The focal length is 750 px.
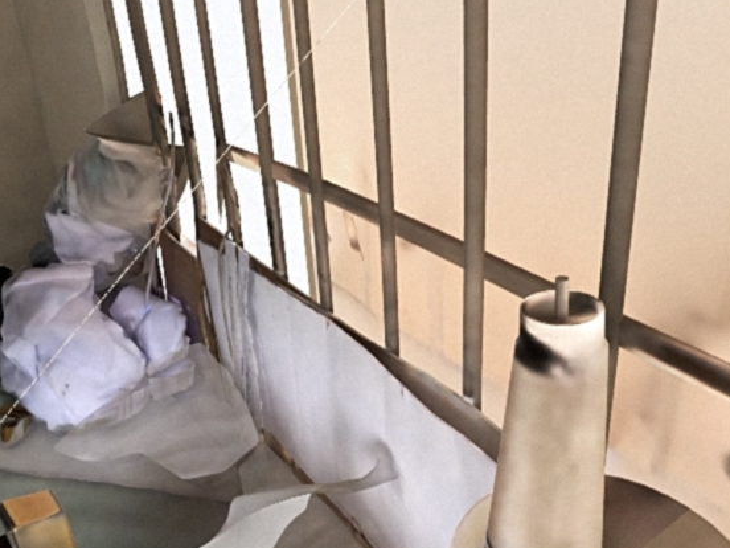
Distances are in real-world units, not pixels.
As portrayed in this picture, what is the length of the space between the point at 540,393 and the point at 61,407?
826mm

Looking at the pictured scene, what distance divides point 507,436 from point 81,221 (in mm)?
862

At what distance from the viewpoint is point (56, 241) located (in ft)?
3.380

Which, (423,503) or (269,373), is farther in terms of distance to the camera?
(269,373)

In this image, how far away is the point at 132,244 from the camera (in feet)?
3.464

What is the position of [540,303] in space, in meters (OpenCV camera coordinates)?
(0.069, 0.012, 0.295)

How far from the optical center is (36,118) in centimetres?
145.7

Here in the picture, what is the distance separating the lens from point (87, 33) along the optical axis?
106.7cm

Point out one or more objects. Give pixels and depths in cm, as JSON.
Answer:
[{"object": "cream thread cone", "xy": [557, 407], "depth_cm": 27.9}]

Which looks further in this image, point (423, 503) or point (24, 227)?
point (24, 227)

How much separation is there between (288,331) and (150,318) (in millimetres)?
359

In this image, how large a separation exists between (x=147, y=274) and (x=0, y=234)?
462 mm

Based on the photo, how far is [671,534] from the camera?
349 millimetres

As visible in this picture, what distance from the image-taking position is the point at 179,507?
0.816 m

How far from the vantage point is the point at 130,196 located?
101.9 cm

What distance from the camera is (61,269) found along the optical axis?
1.013 m

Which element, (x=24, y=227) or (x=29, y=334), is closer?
(x=29, y=334)

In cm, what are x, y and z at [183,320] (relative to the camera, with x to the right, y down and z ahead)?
(-24.8, 6.6, 101.6)
